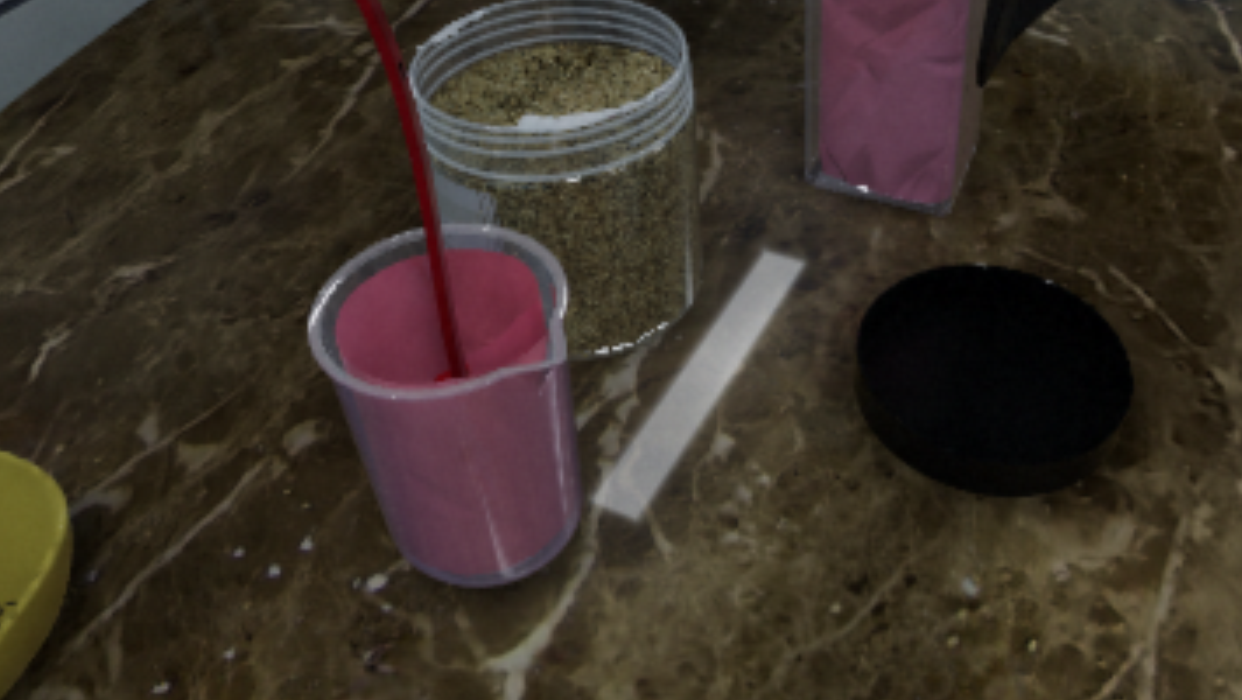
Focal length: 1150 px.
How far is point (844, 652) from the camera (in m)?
0.280
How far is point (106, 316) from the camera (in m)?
0.419
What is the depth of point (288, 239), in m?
0.431
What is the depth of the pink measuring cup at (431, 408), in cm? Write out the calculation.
Actual size ~ 5.5 cm
Endpoints: (342, 415), (573, 398)
Apparent size = sqrt((573 - 342)**2 + (415 - 398)**2) = 232 px
Depth = focal length * actual size / apparent size = 1150 * 5.5 / 232 = 27.3 cm
